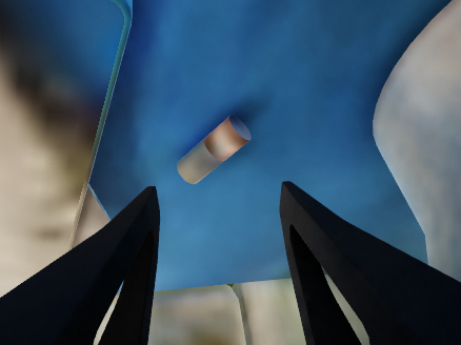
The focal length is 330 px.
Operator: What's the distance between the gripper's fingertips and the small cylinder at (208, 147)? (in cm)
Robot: 3.3
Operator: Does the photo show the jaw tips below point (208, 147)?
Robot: Yes.
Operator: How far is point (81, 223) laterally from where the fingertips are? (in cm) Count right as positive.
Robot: -6.3
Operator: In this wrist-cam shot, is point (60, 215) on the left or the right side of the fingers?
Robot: left
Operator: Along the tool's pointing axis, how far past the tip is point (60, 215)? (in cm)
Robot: 1.2
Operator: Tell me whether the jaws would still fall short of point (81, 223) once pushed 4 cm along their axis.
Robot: No.
